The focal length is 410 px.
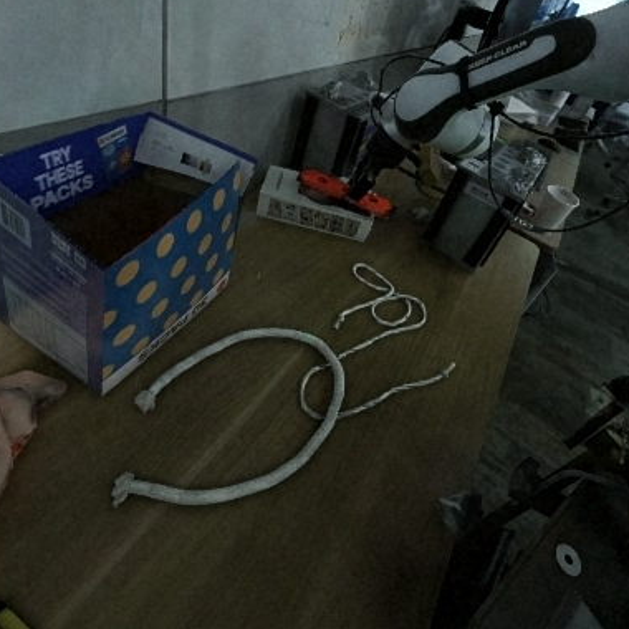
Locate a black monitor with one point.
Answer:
[517,7]

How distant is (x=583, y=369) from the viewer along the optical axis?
173.9 cm

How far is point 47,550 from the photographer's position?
1.485 feet

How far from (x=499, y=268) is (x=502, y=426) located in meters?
0.81

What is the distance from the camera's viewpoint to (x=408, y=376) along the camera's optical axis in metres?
0.65

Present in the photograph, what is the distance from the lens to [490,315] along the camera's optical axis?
78.3 centimetres

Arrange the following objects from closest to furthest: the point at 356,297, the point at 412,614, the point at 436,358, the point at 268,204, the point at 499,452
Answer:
1. the point at 412,614
2. the point at 436,358
3. the point at 356,297
4. the point at 268,204
5. the point at 499,452

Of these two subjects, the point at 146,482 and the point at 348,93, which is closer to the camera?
the point at 146,482

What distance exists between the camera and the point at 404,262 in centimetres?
82.8

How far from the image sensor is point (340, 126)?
0.80 m

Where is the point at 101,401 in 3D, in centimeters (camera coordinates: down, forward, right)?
(8.7, 54.3, -24.3)

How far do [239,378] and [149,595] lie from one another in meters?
0.23

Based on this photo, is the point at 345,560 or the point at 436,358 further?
the point at 436,358

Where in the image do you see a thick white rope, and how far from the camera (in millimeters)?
[146, 487], 486 millimeters

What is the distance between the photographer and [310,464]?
54.5 cm

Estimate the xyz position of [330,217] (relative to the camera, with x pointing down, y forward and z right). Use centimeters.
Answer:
(-21.1, 80.2, 4.3)

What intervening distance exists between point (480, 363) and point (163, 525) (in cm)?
50.8

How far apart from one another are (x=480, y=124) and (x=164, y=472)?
599 mm

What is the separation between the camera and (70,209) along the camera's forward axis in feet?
1.73

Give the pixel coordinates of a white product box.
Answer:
[302,211]
